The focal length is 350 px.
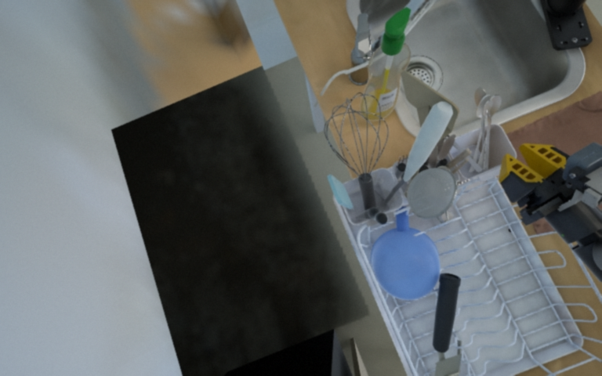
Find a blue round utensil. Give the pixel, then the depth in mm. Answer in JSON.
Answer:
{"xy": [391, 258], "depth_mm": 570}

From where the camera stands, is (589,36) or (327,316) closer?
(589,36)

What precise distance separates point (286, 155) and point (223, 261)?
577 mm

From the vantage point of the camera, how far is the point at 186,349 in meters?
1.569

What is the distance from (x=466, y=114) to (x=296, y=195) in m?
0.909

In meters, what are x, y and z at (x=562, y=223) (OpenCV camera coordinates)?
(0.344, 0.047, 0.463)

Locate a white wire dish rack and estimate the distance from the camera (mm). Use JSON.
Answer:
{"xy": [567, 336], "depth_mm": 612}

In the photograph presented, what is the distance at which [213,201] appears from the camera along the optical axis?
168.6 cm

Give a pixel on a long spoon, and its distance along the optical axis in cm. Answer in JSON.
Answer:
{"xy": [488, 104], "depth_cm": 52.0}

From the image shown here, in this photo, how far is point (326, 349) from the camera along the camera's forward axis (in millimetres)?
1216

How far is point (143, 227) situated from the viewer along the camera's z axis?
1.698m

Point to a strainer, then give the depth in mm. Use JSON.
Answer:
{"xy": [437, 194], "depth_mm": 492}

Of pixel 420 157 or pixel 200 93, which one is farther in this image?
pixel 200 93

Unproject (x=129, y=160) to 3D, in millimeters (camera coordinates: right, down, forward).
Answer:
(-865, -137, 1773)

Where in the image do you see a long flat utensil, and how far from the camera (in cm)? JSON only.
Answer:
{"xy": [433, 129], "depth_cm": 44.8}

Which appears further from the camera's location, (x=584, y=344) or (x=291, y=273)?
(x=291, y=273)

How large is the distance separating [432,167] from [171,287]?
4.670 ft

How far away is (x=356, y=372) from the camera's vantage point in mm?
1065

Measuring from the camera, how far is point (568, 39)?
28.26 inches

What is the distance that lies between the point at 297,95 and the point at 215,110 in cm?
41.9

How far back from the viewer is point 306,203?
1.638m

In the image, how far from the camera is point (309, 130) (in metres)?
1.704
